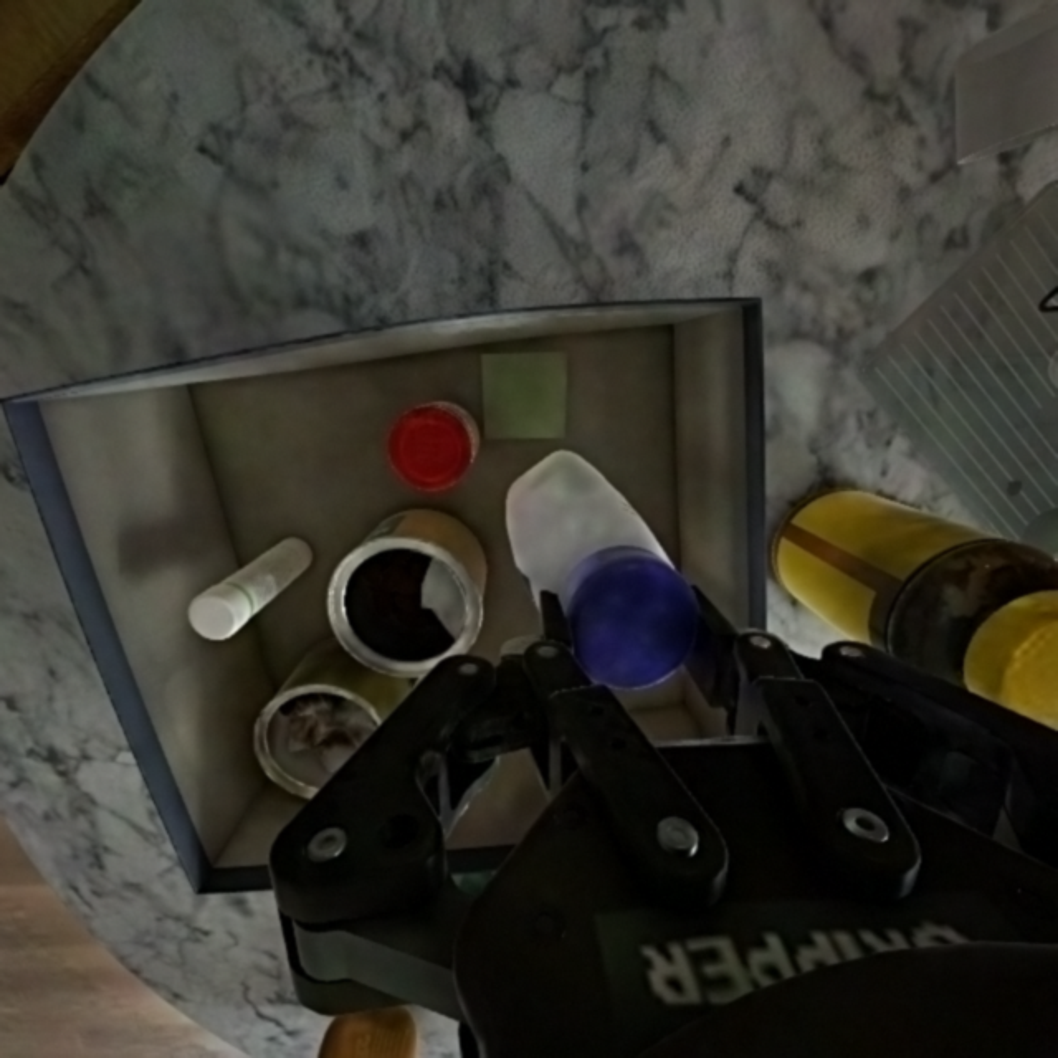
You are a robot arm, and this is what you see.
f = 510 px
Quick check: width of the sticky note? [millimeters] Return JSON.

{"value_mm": 51}

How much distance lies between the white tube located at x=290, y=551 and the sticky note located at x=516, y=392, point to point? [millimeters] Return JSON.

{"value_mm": 172}

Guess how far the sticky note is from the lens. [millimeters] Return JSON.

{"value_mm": 314}

